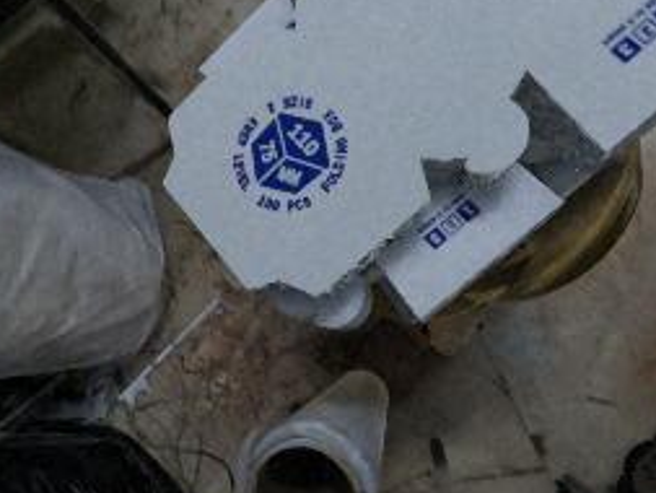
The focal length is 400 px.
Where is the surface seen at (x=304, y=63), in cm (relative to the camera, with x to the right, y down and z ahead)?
(-1.8, -11.3, 28.8)

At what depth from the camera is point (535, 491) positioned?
0.684 m

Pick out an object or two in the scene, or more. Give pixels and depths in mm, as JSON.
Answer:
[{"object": "hollow cylinder", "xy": [335, 476], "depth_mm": 416}]

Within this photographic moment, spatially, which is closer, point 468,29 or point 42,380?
point 468,29

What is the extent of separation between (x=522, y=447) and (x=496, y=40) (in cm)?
71.6

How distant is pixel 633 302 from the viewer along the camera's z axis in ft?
2.430

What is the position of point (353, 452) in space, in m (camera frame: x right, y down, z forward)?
(0.019, 0.162, 0.281)

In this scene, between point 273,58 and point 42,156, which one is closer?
point 273,58

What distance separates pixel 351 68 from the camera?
11.07 inches

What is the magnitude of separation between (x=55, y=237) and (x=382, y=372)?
63.1cm

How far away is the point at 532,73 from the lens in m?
0.261

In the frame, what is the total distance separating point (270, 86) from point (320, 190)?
8.1 centimetres

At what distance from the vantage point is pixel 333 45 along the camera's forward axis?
28.7 centimetres

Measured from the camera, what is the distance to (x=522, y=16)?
270 millimetres

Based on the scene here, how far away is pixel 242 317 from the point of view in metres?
0.851

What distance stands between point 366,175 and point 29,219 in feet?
1.908

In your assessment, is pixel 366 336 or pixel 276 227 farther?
pixel 366 336

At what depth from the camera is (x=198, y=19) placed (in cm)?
103.7
